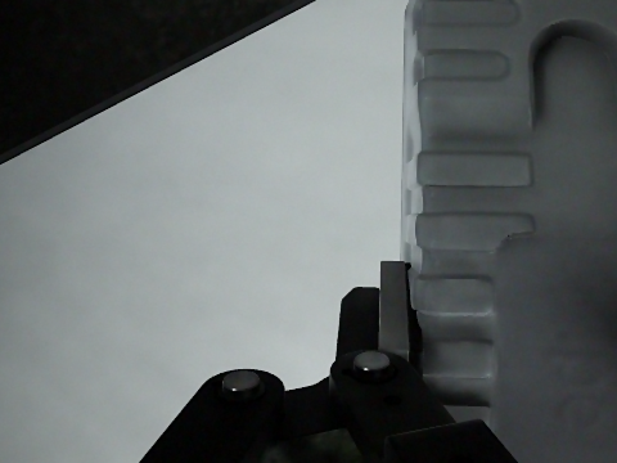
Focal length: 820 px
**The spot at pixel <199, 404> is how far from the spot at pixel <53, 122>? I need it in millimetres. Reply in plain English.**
A straight line from the spot at pixel <53, 122> to the spot at pixel <199, 404> would be 992 millimetres long.

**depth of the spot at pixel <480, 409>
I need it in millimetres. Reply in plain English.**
The z-distance from the camera to the spot at pixel <480, 409> is 132 millimetres.

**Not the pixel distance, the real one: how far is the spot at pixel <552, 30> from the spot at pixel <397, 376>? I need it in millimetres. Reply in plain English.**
The distance from the spot at pixel <552, 30> to the spot at pixel <397, 376> is 68 millimetres.

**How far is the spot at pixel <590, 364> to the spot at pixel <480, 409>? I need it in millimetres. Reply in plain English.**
Straight-line distance, the spot at pixel <590, 364> to the spot at pixel <480, 409>: 19 millimetres.

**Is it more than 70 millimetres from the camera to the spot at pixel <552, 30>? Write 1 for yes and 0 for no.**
1

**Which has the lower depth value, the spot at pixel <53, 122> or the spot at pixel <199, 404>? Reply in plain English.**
Weighing the spot at pixel <53, 122> against the spot at pixel <199, 404> for camera distance, the nearer is the spot at pixel <199, 404>.

